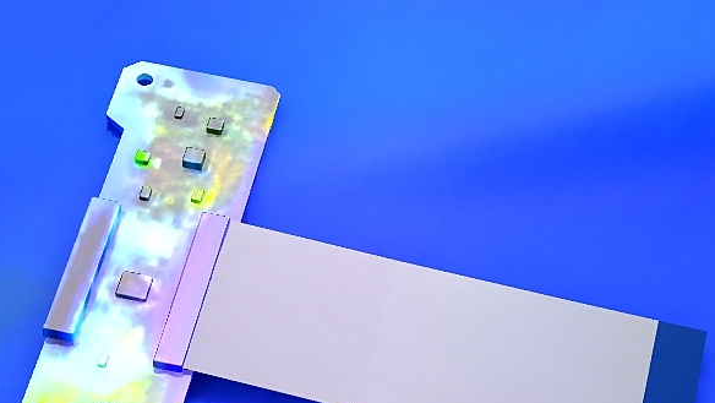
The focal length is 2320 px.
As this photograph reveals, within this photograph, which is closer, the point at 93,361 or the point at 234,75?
the point at 93,361

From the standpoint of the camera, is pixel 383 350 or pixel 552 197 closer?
pixel 383 350

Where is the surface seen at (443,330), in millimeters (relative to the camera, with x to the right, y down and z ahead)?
(16, 24, 441)

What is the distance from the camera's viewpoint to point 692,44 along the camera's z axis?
0.502m

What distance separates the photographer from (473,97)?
0.486 metres

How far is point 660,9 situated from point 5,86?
0.472 ft

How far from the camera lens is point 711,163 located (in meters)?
0.483

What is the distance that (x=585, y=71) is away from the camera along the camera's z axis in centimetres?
49.4

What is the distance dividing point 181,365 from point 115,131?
0.065 m

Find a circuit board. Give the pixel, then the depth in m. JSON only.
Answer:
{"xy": [116, 325], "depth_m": 0.437}

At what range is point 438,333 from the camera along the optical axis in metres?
0.440

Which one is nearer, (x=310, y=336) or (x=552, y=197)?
(x=310, y=336)

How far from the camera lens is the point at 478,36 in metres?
0.502

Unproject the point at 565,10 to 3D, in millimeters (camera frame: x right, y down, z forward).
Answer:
(46, -42, 510)

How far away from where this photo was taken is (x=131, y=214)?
45.5cm

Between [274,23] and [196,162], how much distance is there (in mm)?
51

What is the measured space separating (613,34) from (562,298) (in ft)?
0.248

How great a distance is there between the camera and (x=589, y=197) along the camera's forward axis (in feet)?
1.555
